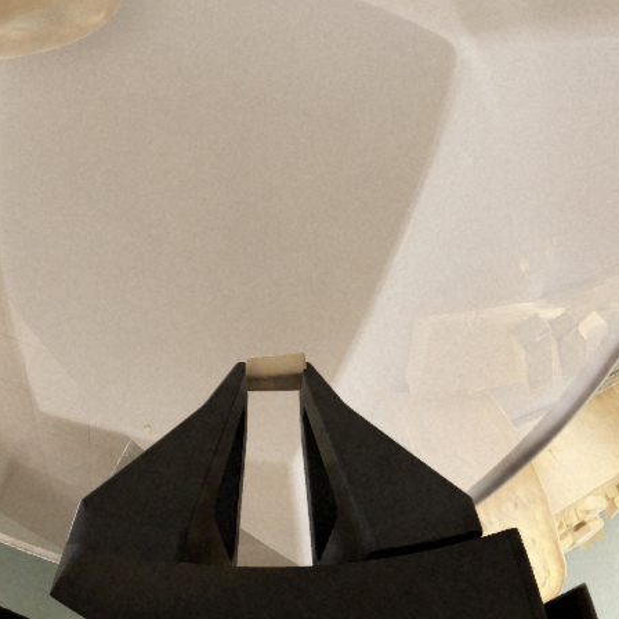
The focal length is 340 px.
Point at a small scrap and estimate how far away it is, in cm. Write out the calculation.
Position in the image: (265, 368)
Endpoints: (275, 355), (275, 391)
Span in the image = 391 - 355 = 36 px
Real span ≈ 1.2 cm
Distance = focal length × real span / span in the image = 340 × 1.2 / 36 = 11.3 cm
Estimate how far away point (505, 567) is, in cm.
3.0
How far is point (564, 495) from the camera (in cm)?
14.1
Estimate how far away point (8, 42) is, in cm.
4.9
